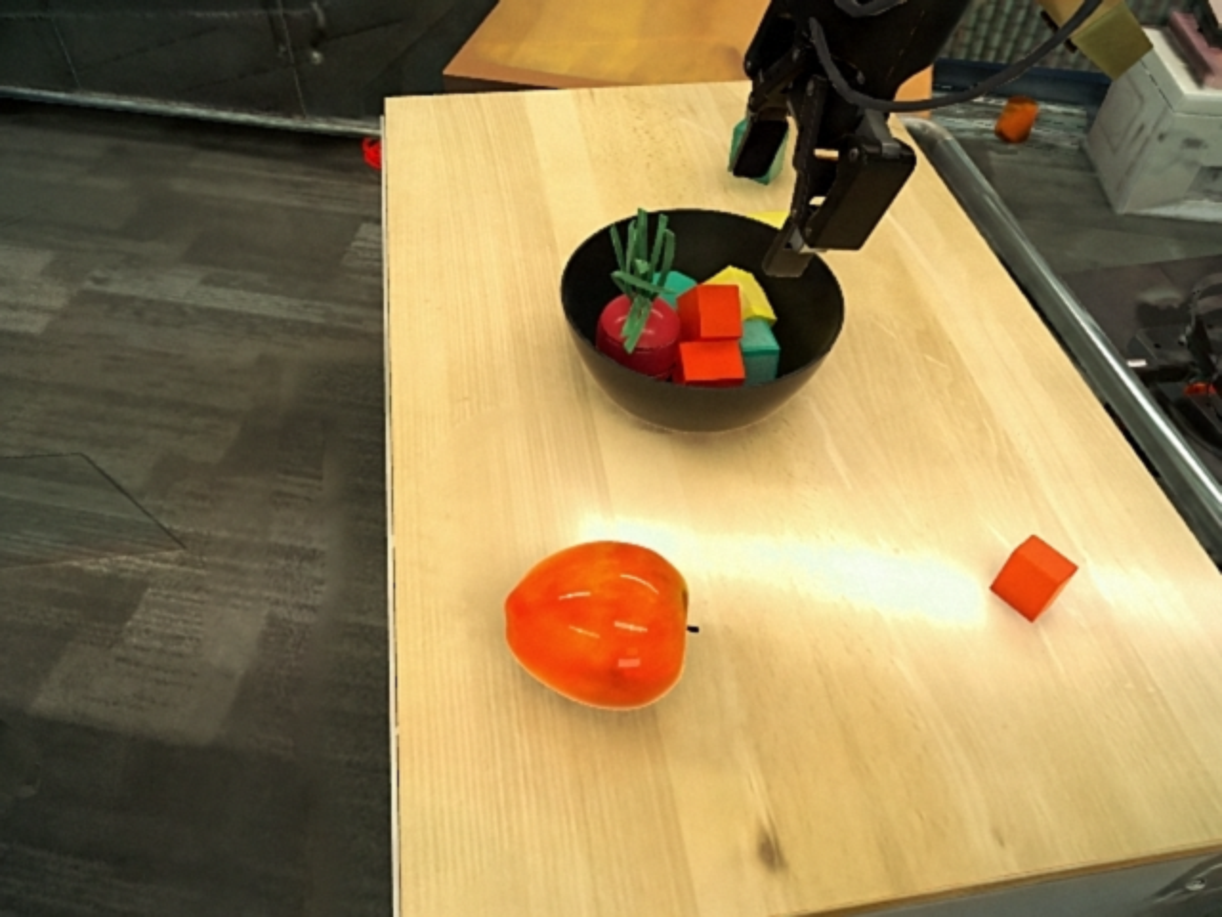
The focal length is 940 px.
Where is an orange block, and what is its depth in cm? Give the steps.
Position in the image: (713, 323)
Endpoints: (709, 285), (709, 341)
Apparent size = 341 − 285 = 56 px
Physical size ≈ 3.4 cm
Depth = focal length × physical size ÷ apparent size = 940 × 3.4 ÷ 56 = 57.1 cm
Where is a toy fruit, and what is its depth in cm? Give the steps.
Position in the image: (569, 600)
Endpoints: (506, 624), (686, 624)
Apparent size = 686 − 506 = 180 px
Physical size ≈ 8.3 cm
Depth = focal length × physical size ÷ apparent size = 940 × 8.3 ÷ 180 = 43.3 cm
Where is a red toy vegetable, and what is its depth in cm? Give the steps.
Position in the image: (636, 310)
Endpoints: (635, 219), (641, 347)
Apparent size = √((641 − 635)² + (347 − 219)²) = 128 px
Physical size ≈ 7.3 cm
Depth = focal length × physical size ÷ apparent size = 940 × 7.3 ÷ 128 = 53.6 cm
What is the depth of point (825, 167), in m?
0.45
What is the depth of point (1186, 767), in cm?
44.5
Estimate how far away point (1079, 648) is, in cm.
48.6
